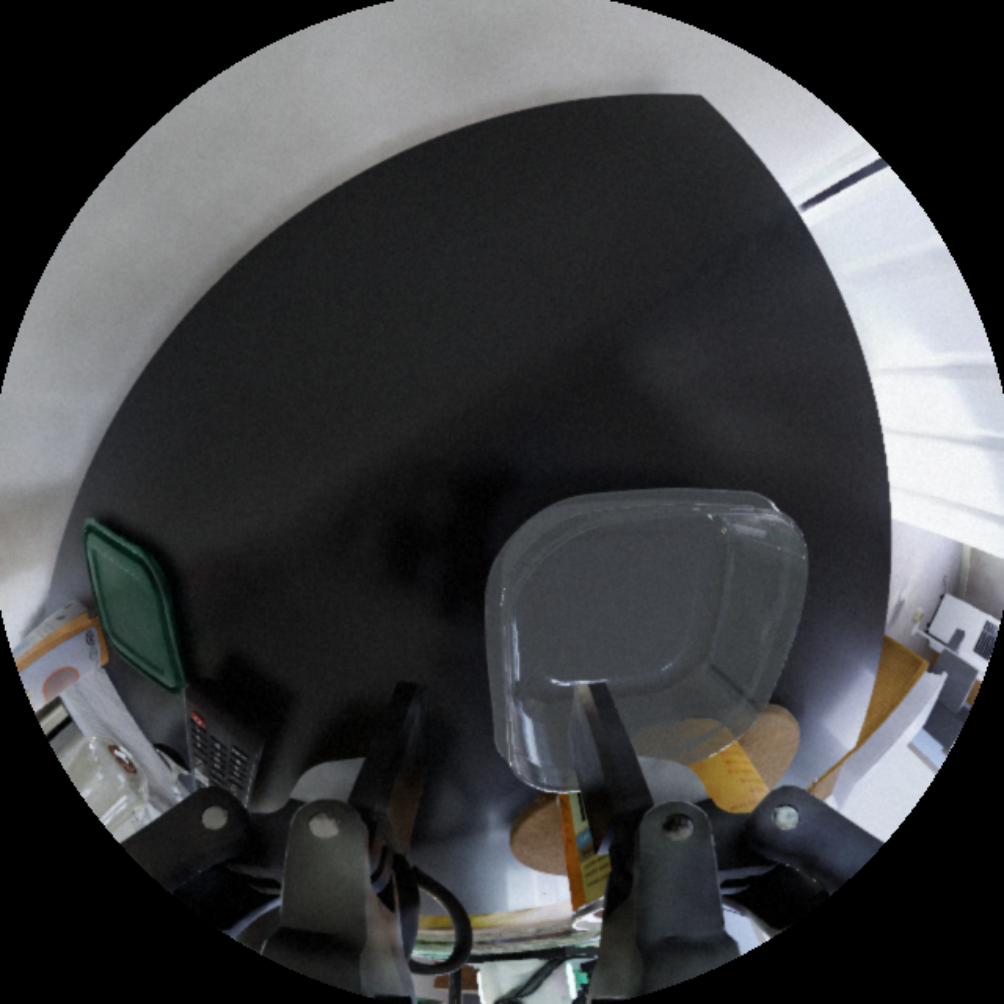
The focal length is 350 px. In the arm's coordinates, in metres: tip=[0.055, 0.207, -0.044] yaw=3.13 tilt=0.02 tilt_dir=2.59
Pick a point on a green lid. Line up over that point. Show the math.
Green lid: at (151, 647)
Going straight down, the gripper lands at: (501, 700)
Offset right in the picture ≈ -0.178 m
Offset up in the picture ≈ -0.026 m (measured in the arm's xy plane; from this camera angle, the point appears above the landing spot)
Picture right, in the arm's axes = (cos(yaw), sin(yaw)) = (cos(3.13), sin(3.13)) = (-1.000, 0.012)
Picture up, in the arm's axes = (-sin(yaw), cos(yaw)) = (-0.012, -1.000)
Move = offset right * picture right + offset up * picture up = -0.178 * (-1.000, 0.012) + (-0.026) * (-0.012, -1.000) = (0.178, 0.024) m
Goal = tip + move = (0.055, 0.207) + (0.178, 0.024) = (0.233, 0.231) m
Length of the move = sqrt(0.178^2 + 0.024^2) = 0.180 m
Lined up already (within 0.02 m)? 0.180 >= 0.02, so no
